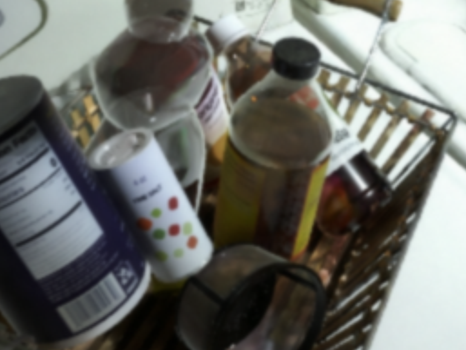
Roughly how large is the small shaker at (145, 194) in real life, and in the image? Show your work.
Real size: about 9.8 cm
Edges: (114, 136), (190, 277)
Apparent size = sqrt((190 - 114)^2 + (277 - 136)^2) = 160 px
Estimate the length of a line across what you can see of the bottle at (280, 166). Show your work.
Real size: about 6.8 cm
Edges: (223, 153), (324, 176)
Apparent size = sqrt((324 - 223)^2 + (176 - 153)^2) = 104 px
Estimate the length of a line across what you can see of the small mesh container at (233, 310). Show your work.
Real size: about 9.7 cm
Edges: (181, 287), (313, 346)
Apparent size = sqrt((313 - 181)^2 + (346 - 287)^2) = 145 px
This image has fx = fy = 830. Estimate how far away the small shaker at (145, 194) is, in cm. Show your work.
Distance from the camera = focal length * real size / apparent size = 830 * 9.8 / 160 = 50.8 cm
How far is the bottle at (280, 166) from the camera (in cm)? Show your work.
Distance from the camera = focal length * real size / apparent size = 830 * 6.8 / 104 = 54.3 cm
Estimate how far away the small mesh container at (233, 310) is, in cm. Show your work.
Distance from the camera = focal length * real size / apparent size = 830 * 9.7 / 145 = 55.5 cm
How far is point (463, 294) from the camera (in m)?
0.648
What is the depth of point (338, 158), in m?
0.613
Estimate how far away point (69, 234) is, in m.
0.450
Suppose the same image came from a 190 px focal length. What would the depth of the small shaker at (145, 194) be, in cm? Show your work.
Distance from the camera = focal length * real size / apparent size = 190 * 9.8 / 160 = 11.6 cm
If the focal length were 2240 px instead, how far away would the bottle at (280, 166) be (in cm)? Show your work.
Distance from the camera = focal length * real size / apparent size = 2240 * 6.8 / 104 = 146.5 cm
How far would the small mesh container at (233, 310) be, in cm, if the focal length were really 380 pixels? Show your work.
Distance from the camera = focal length * real size / apparent size = 380 * 9.7 / 145 = 25.4 cm
